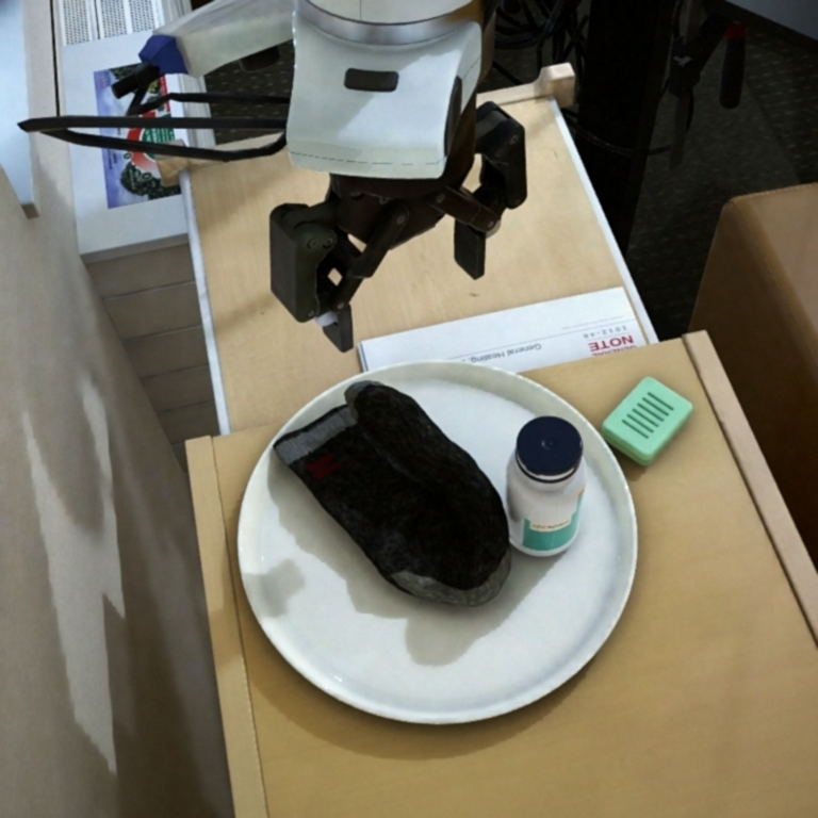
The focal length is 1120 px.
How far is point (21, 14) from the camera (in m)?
0.996
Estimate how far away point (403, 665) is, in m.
0.705
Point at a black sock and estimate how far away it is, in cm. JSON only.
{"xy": [441, 491], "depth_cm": 73.8}
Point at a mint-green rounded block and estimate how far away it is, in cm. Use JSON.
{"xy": [649, 429], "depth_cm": 77.6}
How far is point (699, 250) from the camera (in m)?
1.810
